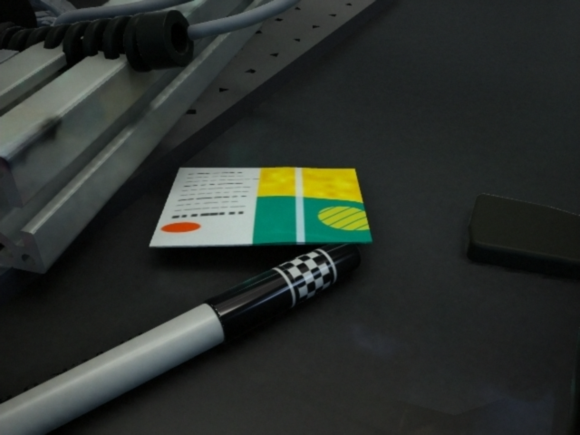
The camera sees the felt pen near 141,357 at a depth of 0.135 metres.
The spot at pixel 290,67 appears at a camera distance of 0.289 metres.
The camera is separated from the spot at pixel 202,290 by 0.170 metres.
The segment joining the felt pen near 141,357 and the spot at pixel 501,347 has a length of 0.098 metres.
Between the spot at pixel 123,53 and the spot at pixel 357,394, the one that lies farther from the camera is the spot at pixel 123,53.
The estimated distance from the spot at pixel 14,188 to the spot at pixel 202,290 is 0.060 metres.
